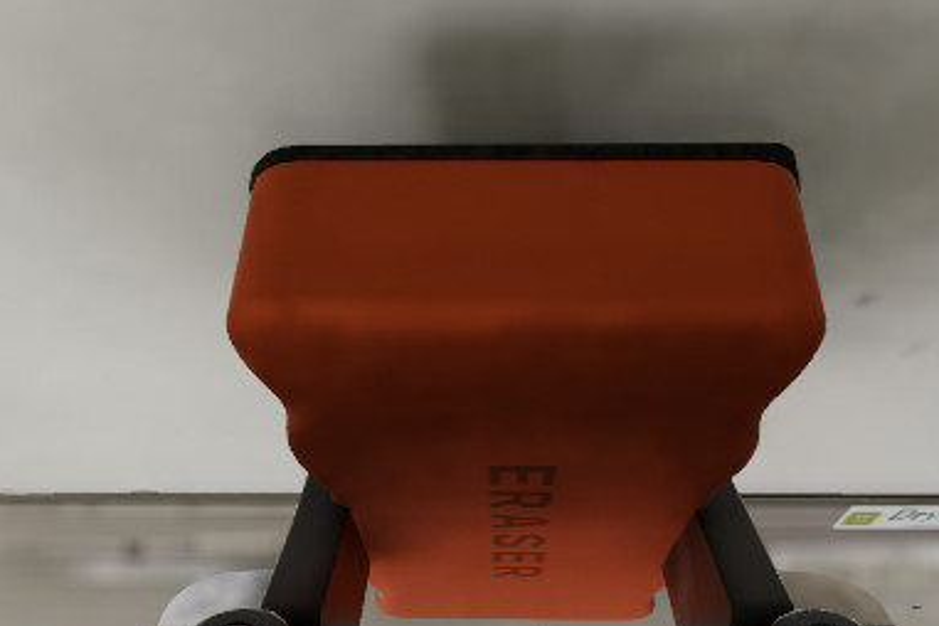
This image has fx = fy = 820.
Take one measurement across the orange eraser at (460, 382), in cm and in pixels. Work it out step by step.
Physical size ≈ 5.2 cm
Opposite edges: (261, 382), (792, 382)
Size in pixels = 792 - 261 = 531 px
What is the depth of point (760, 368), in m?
0.077
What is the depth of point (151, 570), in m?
0.226
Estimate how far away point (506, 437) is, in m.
0.090
